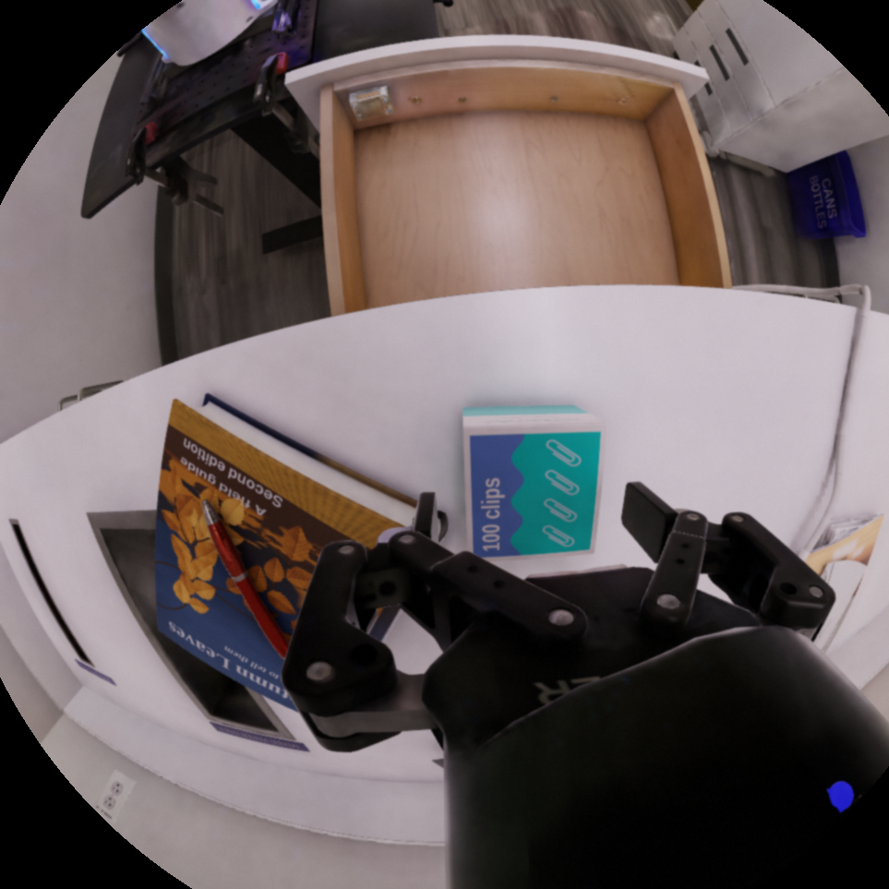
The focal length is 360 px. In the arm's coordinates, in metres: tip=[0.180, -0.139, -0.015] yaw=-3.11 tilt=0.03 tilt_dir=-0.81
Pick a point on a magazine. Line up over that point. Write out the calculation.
Magazine: at (834, 551)
Going straight down, the gripper lands at: (526, 489)
Offset right in the image ≈ 0.377 m
Offset up in the image ≈ -0.122 m
Image right, in the arm's axes = (cos(yaw), sin(yaw)) = (cos(-3.11), sin(-3.11)) = (-1.000, -0.032)
Image up, in the arm's axes = (-sin(yaw), cos(yaw)) = (0.032, -1.000)
Move = offset right × image right + offset up × image up = 0.377 × (-1.000, -0.032) + (-0.122) × (0.032, -1.000) = (-0.381, 0.110) m
New position = tip + move = (0.180, -0.139) + (-0.381, 0.110) = (-0.201, -0.029) m
Distance to move = √((-0.381)² + 0.110²) = 0.397 m
Lined up before the move (within 0.02 m)? 0.397 ≥ 0.02, so no
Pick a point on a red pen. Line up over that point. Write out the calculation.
Red pen: at (244, 585)
Going straight down, the gripper lands at: (526, 489)
Offset right in the image ≈ -0.178 m
Offset up in the image ≈ -0.069 m
Image right, in the arm's axes = (cos(yaw), sin(yaw)) = (cos(-3.11), sin(-3.11)) = (-1.000, -0.032)
Image up, in the arm's axes = (-sin(yaw), cos(yaw)) = (0.032, -1.000)
Move = offset right × image right + offset up × image up = -0.178 × (-1.000, -0.032) + (-0.069) × (0.032, -1.000) = (0.176, 0.075) m
New position = tip + move = (0.180, -0.139) + (0.176, 0.075) = (0.356, -0.064) m
Distance to move = √(0.176² + 0.075²) = 0.191 m
Lined up before the move (within 0.02 m)? 0.191 ≥ 0.02, so no
